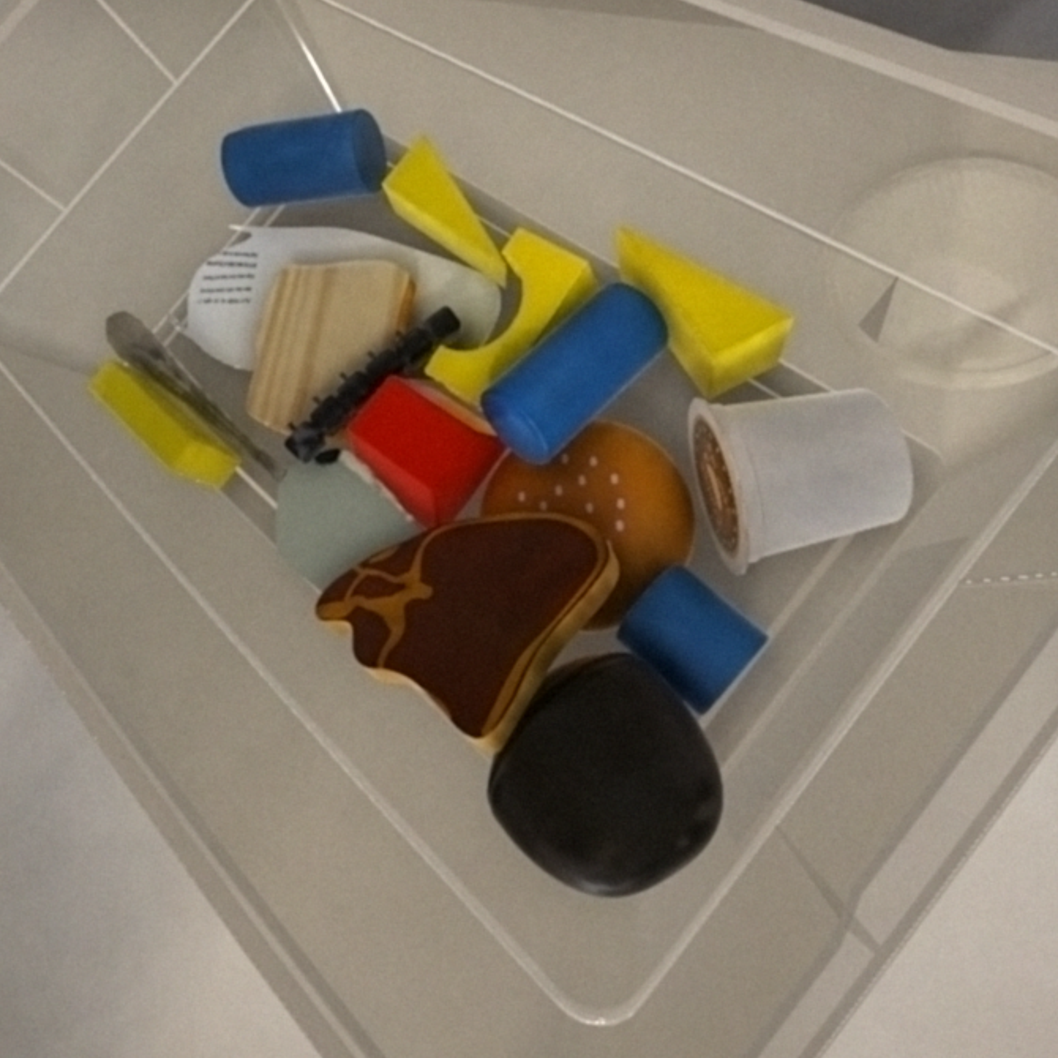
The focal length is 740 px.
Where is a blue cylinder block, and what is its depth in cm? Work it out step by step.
Location: (544, 412)
Edges: (500, 440), (650, 299)
Apparent span = √((650 - 500)² + (440 - 299)²) = 206 px
Physical span ≈ 6.3 cm
Depth = focal length · physical span / apparent span = 740 · 6.3 / 206 = 22.6 cm
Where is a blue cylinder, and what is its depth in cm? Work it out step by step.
Location: (322, 163)
Edges: (222, 173), (384, 148)
Apparent span = √((384 - 222)² + (173 - 148)²) = 164 px
Physical span ≈ 6.6 cm
Depth = focal length · physical span / apparent span = 740 · 6.6 / 164 = 29.8 cm
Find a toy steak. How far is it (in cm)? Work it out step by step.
Location: (499, 630)
Edges: (402, 683), (522, 513)
Apparent span = √((522 - 402)² + (683 - 513)²) = 208 px
Physical span ≈ 5.9 cm
Depth = focal length · physical span / apparent span = 740 · 5.9 / 208 = 21.0 cm
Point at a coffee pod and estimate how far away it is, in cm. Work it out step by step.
Location: (817, 468)
Edges: (698, 491), (904, 439)
Apparent span = √((904 - 698)² + (491 - 439)²) = 212 px
Physical span ≈ 5.6 cm
Depth = focal length · physical span / apparent span = 740 · 5.6 / 212 = 19.5 cm
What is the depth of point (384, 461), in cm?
24.0
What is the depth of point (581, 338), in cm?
22.1
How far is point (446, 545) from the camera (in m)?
0.23
